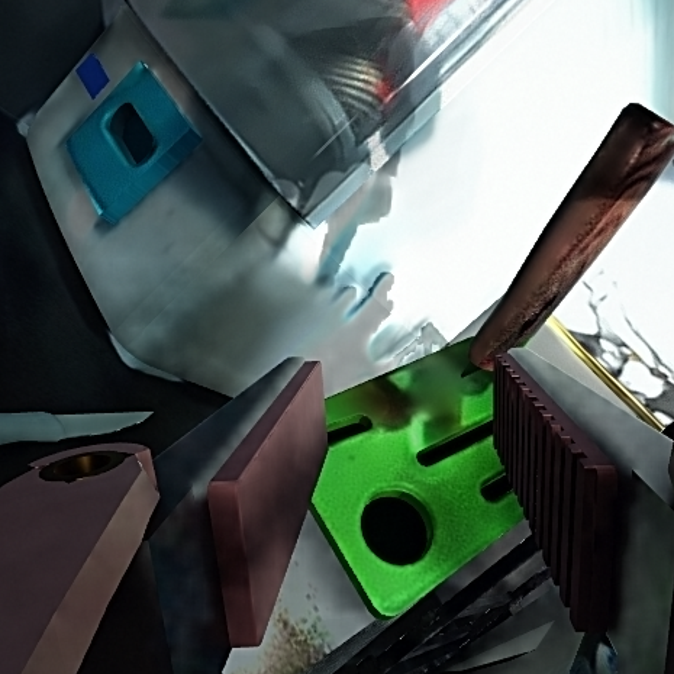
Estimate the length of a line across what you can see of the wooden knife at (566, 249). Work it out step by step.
True size ≈ 2.2 cm
Opposite edges: (540, 232), (591, 266)
Size in the image = √((591 − 540)² + (266 − 232)²) = 61 px
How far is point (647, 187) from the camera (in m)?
0.173
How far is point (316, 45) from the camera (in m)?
0.405
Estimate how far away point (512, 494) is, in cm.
19.9
